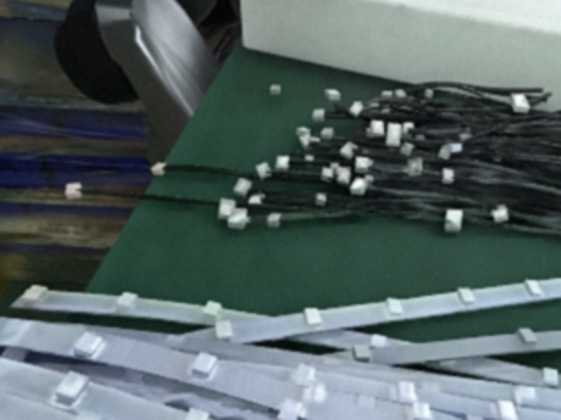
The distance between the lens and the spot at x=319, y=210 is 9 in.
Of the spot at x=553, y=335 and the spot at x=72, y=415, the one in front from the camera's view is the spot at x=72, y=415.
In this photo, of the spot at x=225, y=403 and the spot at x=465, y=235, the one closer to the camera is the spot at x=225, y=403.
